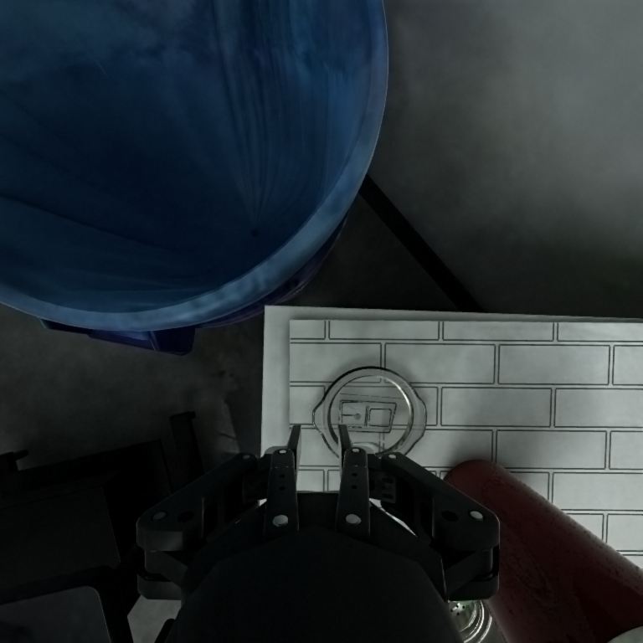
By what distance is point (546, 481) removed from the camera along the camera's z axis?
245 mm

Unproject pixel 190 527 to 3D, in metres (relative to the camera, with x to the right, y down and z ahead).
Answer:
(-0.047, 0.074, 0.100)

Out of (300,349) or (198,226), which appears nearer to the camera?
(300,349)

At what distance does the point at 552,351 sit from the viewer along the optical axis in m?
0.24

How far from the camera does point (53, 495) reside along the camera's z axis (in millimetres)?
855

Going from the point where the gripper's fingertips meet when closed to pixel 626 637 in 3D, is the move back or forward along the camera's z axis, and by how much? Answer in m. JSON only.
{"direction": "back", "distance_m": 0.092}

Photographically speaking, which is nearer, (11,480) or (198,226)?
(198,226)

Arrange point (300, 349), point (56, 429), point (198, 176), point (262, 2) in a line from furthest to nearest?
point (56, 429) → point (198, 176) → point (262, 2) → point (300, 349)

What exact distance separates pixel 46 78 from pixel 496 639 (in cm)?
107.9

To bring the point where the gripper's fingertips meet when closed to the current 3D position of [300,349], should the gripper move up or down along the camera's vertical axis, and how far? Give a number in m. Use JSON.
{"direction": "up", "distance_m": 0.059}

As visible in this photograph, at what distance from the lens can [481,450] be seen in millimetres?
245

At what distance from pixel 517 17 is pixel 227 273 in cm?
73.3

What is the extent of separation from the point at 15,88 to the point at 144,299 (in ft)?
1.19

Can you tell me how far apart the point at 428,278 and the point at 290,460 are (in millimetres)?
1100

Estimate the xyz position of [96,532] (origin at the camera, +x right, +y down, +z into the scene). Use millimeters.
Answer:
(-683, 642, 845)

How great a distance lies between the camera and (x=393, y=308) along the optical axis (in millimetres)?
1123

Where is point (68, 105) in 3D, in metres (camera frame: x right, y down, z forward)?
(-0.422, -0.359, 0.463)

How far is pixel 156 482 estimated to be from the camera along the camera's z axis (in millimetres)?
1033

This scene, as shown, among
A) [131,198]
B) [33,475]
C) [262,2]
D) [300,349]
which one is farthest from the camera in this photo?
[33,475]

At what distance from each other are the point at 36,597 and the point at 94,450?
108.2cm

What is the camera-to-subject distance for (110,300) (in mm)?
327

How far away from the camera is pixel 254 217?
875mm

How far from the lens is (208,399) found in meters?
1.14

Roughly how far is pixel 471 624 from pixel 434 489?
522 mm

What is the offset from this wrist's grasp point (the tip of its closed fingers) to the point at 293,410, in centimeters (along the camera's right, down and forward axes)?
(-2.3, -0.5, 4.7)

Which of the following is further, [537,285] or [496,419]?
[537,285]

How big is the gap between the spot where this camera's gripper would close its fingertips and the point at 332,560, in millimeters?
143
